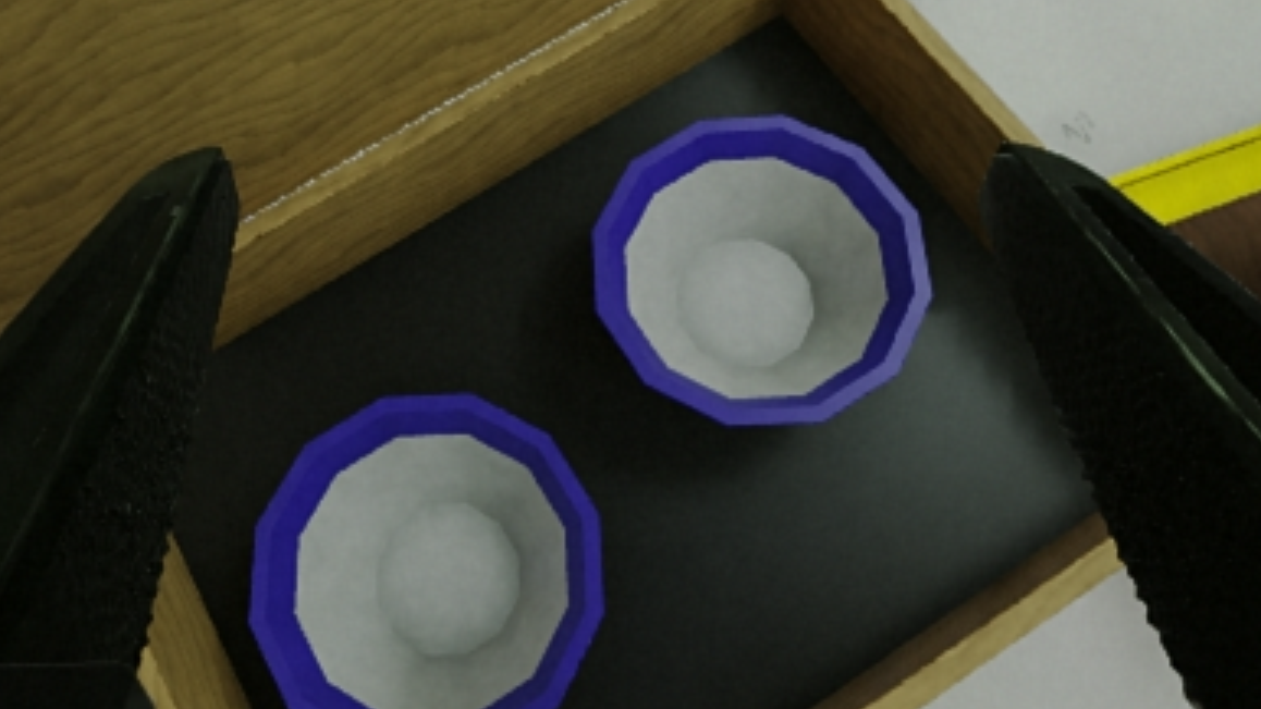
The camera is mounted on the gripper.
Prompt: will need to grip the dish seen at (775, 321), how wide is it
Give it in cm.
Response: 8.2 cm

Prompt: depth from camera for the dish seen at (775, 321)
Give it in cm.
Response: 28.2 cm

